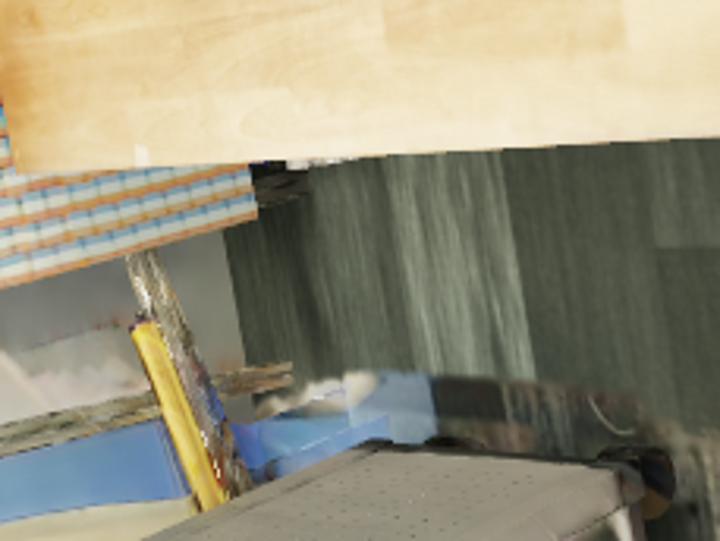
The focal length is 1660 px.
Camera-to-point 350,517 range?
Approximately 2.20 metres.
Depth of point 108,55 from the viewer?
Approximately 1.81 metres.
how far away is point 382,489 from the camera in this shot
Approximately 2.31 metres.
